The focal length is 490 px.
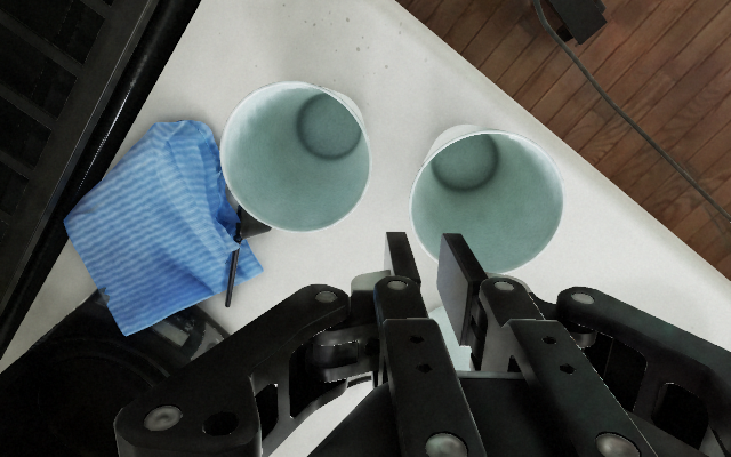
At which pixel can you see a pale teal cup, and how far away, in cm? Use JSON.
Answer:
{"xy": [267, 166], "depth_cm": 33.9}

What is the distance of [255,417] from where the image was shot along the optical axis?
8.1cm

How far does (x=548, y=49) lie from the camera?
1.20 metres

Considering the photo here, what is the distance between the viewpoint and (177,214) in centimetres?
43.0

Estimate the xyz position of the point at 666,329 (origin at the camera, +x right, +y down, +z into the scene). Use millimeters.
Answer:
(68, 23, 111)

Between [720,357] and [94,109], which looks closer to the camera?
[720,357]

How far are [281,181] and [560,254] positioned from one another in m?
0.25

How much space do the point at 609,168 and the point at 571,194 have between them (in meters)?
0.99

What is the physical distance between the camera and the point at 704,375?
0.10 metres

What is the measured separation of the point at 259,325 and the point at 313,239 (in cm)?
33.4

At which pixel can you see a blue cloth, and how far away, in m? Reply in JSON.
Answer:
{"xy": [176, 221], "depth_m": 0.435}

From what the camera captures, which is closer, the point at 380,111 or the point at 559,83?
the point at 380,111

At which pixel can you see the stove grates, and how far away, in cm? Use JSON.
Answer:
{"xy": [95, 88], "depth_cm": 37.5}

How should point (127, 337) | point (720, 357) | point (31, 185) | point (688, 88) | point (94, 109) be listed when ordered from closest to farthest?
point (720, 357) < point (94, 109) < point (31, 185) < point (127, 337) < point (688, 88)

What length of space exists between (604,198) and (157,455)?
0.41m

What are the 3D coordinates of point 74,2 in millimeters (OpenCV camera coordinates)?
(-242, -188, 407)

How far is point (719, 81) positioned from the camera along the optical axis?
3.844 ft

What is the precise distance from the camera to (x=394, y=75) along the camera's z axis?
0.38m

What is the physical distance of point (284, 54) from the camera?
0.39m

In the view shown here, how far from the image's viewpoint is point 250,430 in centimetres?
7.9
